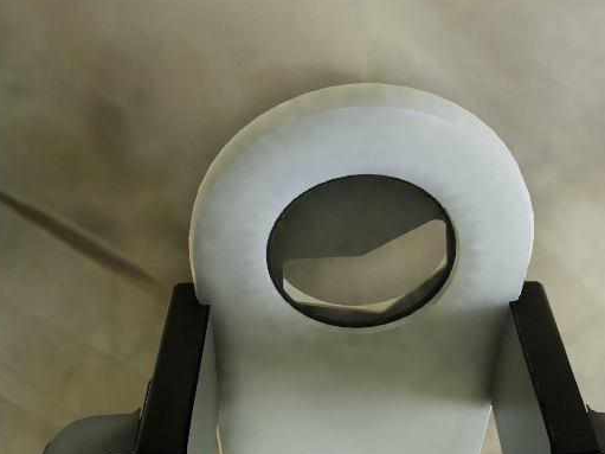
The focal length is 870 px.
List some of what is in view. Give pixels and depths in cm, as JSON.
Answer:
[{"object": "white bottle opener", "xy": [341, 436], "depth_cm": 14.8}]

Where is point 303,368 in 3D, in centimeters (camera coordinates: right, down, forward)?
(0.0, 2.3, 13.9)

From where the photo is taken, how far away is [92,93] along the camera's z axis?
144 mm

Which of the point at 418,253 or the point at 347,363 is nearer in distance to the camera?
the point at 347,363

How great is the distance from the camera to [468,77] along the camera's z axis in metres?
0.144

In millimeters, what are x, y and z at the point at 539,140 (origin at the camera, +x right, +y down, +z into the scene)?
(41, -15, 151)

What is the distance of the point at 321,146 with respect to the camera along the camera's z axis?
117 millimetres

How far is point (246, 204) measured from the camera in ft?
0.401

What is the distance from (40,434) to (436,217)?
107 millimetres

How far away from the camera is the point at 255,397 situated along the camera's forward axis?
0.469 feet

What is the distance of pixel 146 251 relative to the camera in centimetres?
16.1

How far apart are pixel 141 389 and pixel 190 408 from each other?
0.069m

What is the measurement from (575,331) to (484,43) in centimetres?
6.6

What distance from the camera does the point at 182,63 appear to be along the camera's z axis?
0.141m

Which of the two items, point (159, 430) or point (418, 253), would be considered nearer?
point (159, 430)

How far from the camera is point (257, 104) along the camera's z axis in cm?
14.6

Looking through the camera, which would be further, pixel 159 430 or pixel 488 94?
pixel 488 94

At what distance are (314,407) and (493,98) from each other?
0.059m
